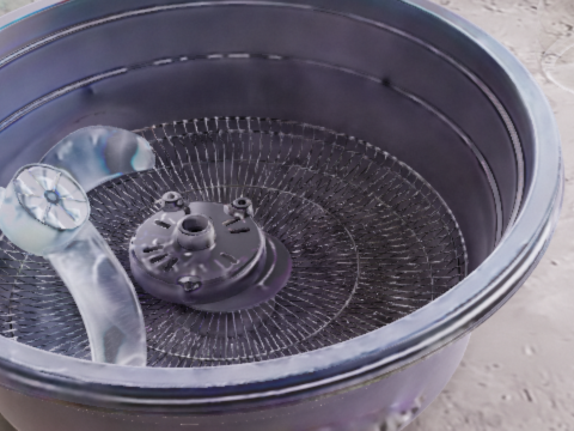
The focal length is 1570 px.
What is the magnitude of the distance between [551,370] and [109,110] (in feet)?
1.630

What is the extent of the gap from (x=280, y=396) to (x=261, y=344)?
0.229 meters

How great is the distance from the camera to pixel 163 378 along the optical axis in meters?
1.075

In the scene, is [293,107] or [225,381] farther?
[293,107]

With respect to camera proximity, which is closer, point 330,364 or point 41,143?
point 330,364

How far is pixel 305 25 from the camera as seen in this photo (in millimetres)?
1498

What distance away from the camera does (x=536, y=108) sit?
4.289 ft

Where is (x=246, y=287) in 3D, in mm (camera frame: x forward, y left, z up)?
(1359, 35, -63)

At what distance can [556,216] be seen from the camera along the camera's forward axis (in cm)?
123.0

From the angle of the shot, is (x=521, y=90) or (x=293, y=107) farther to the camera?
(x=293, y=107)

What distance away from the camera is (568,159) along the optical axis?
1556mm

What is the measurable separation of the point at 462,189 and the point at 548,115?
0.145 meters

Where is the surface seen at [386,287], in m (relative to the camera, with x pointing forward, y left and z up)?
(1.412, -0.090, -0.065)

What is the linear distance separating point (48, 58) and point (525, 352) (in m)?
0.516

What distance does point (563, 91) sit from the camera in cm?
164.8

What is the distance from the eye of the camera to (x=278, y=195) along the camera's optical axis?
1.521 m

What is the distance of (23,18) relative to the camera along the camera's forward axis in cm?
144.7
